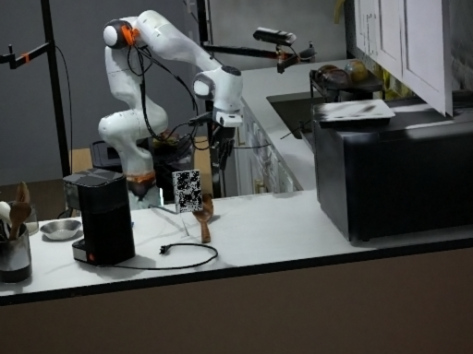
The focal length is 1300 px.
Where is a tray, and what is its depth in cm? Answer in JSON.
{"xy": [372, 115], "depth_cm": 381.3}
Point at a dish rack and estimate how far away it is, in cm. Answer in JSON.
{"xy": [368, 88], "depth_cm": 470.1}
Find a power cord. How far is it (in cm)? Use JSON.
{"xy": [165, 249], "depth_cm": 389.0}
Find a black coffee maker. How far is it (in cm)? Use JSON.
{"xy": [93, 199], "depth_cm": 375.6}
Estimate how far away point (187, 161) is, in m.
4.812
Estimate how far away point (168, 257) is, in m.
3.859
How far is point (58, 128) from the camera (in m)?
4.906
